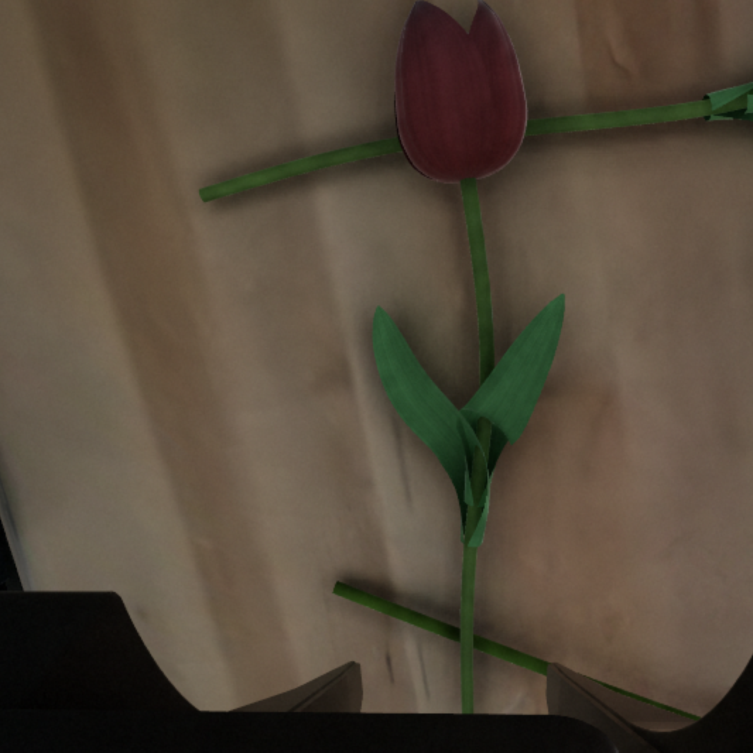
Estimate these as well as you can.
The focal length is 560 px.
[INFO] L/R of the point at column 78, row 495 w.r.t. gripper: left
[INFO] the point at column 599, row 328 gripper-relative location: right by 4.9 cm / up by 6.9 cm / forward by 7.6 cm
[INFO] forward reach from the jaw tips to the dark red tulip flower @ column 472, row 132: 4.5 cm
